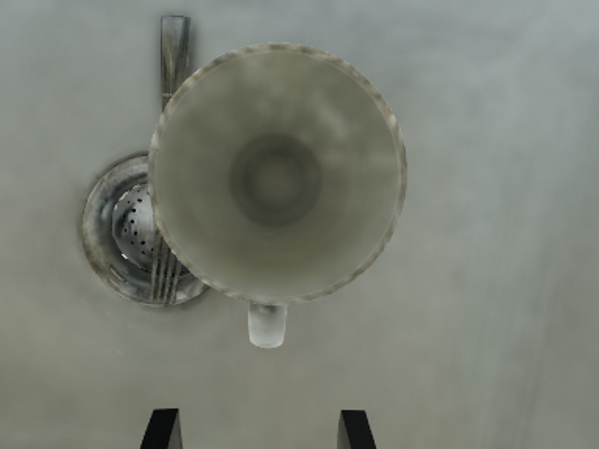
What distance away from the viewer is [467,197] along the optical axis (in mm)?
301

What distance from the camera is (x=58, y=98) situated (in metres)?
0.272

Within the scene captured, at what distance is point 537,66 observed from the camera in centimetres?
28.3

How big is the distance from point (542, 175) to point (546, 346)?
0.109 m

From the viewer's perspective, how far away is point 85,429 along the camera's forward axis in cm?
28.3

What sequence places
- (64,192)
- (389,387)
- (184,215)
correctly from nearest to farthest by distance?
(184,215), (64,192), (389,387)

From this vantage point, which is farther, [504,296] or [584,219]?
[504,296]

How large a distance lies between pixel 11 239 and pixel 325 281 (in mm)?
247

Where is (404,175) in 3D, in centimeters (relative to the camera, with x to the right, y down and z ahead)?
(3.7, -1.7, 14.6)

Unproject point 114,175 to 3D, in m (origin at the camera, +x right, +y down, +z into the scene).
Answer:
(-0.135, -0.036, 0.281)

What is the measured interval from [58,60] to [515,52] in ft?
1.035

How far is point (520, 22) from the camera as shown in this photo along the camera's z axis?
0.876ft

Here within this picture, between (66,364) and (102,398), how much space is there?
0.037m

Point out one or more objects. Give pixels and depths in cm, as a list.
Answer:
- white mug (244, 152): 27.4 cm

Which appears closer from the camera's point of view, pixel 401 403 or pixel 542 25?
pixel 542 25

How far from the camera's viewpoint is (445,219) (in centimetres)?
30.3

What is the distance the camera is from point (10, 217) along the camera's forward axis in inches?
10.71

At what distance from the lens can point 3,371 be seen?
0.905 feet
